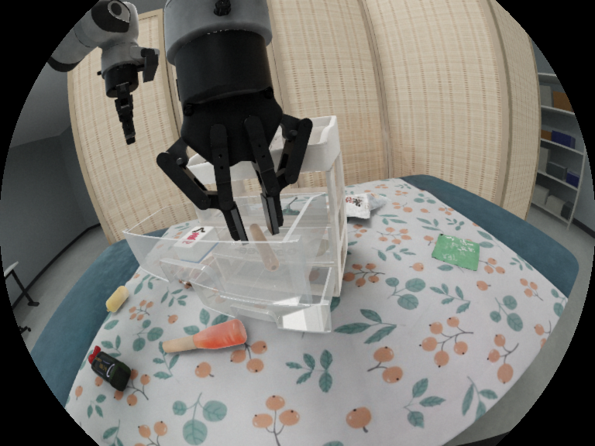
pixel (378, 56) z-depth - 697 millimetres.
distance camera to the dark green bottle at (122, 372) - 157 millimetres.
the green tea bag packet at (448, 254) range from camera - 307 millimetres.
